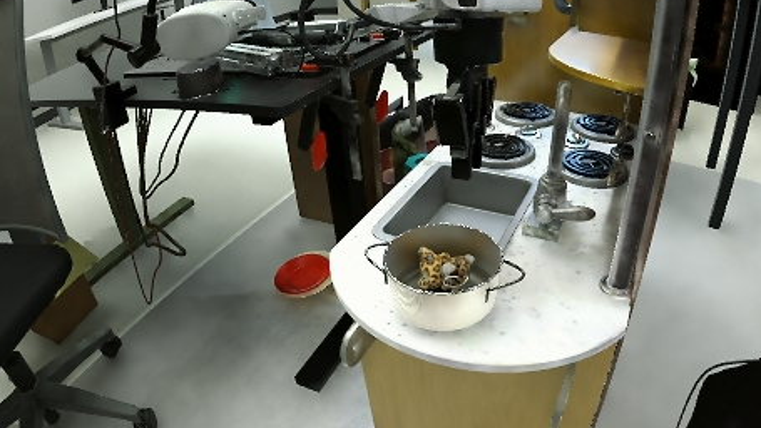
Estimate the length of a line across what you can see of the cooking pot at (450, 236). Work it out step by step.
Actual size ~ 13.3 cm
Opposite edges: (393, 301), (496, 242)
Size in the image = sqrt((496 - 393)**2 + (301 - 242)**2) = 119 px
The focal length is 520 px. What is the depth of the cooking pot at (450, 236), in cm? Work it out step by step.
Depth = focal length * actual size / size in the image = 520 * 13.3 / 119 = 58.1 cm
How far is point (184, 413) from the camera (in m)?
1.109
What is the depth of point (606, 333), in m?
0.544
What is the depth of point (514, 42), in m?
1.044
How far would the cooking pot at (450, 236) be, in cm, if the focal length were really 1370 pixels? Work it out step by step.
Depth = focal length * actual size / size in the image = 1370 * 13.3 / 119 = 153.1 cm
